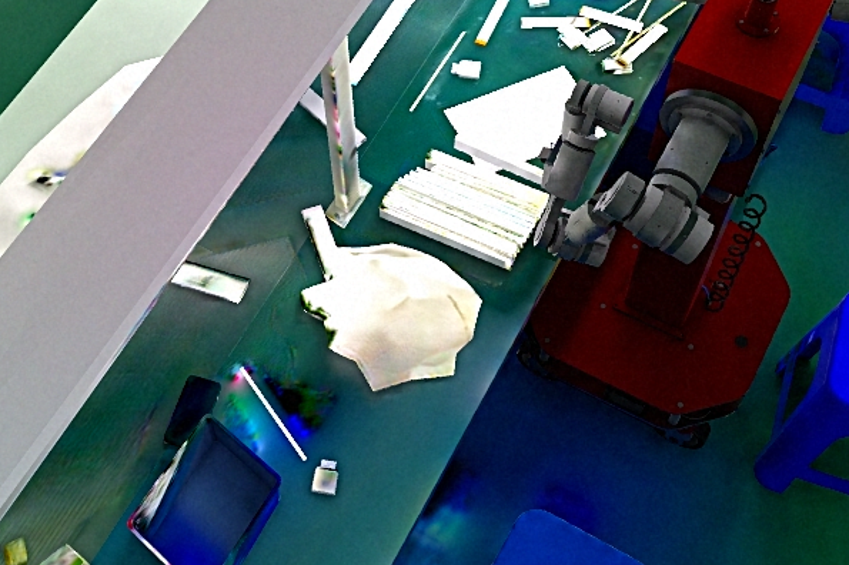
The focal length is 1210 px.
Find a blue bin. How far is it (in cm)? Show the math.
Pixel: (189, 534)
Opposite edges: (161, 474), (254, 542)
Span in pixels = √((254 − 161)² + (542 − 474)²) = 115 px
True span ≈ 19.5 cm
Depth = focal length × true span ÷ span in pixels = 1210 × 19.5 ÷ 115 = 205.2 cm
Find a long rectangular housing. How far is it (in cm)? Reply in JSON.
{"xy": [537, 176], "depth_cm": 236.0}
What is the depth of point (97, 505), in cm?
215.9
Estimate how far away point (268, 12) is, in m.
1.062
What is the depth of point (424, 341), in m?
2.237
